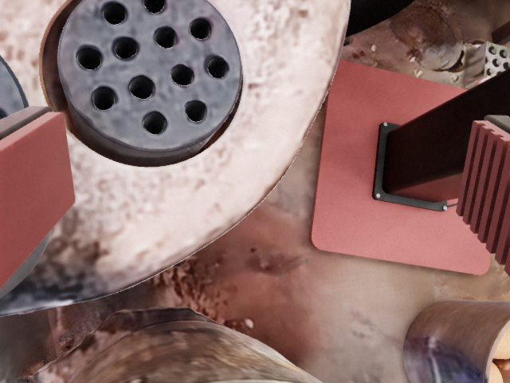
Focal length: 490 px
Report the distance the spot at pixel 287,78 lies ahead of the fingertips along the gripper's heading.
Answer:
6.8 inches
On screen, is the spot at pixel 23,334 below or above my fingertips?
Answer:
below
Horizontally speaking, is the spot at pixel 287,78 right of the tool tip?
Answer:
yes
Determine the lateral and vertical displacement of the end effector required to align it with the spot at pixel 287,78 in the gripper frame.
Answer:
0.5 inches right / 0.6 inches down
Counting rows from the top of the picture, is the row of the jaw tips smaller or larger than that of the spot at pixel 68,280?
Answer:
smaller
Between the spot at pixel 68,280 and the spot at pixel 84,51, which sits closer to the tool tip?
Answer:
the spot at pixel 68,280
